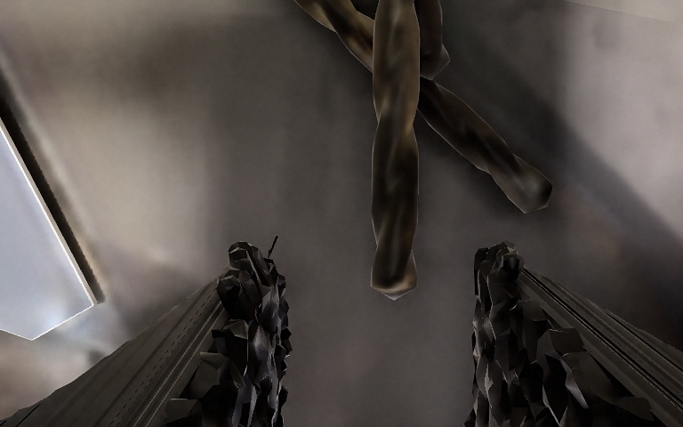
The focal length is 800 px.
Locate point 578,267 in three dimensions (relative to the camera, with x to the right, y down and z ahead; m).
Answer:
(0.035, 0.008, 0.119)

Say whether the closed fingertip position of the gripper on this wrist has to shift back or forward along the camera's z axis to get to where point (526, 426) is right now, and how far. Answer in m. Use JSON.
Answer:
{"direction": "back", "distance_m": 0.022}

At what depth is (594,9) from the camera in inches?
4.57

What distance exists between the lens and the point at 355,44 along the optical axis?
113 millimetres

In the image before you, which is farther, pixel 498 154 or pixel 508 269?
pixel 498 154

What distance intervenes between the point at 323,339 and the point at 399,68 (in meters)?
0.045

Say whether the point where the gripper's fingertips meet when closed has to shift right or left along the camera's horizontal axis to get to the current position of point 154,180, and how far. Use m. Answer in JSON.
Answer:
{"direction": "left", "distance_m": 0.032}

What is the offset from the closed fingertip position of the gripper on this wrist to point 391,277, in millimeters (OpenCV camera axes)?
(3, -2, 18)

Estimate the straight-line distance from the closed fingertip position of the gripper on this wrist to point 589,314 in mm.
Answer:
28

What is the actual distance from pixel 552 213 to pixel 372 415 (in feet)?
0.135

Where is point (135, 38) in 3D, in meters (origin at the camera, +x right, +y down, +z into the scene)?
(-0.031, -0.026, 0.121)

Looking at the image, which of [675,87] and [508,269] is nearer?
[508,269]

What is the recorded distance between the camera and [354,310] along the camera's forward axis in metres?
0.122

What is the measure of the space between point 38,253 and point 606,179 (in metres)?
0.084

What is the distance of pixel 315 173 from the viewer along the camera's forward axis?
0.121 metres

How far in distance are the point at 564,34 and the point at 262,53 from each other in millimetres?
44

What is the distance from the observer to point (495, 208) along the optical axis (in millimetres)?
119

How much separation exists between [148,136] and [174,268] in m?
0.021

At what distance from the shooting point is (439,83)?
11.8 centimetres

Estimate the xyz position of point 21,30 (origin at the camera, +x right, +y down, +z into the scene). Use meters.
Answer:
(-0.049, -0.028, 0.122)

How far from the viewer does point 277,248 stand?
12.2 cm

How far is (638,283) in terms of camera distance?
4.67 inches

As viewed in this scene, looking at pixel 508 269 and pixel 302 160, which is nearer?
pixel 508 269

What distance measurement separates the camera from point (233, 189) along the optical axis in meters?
0.122

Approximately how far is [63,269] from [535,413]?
0.083 m
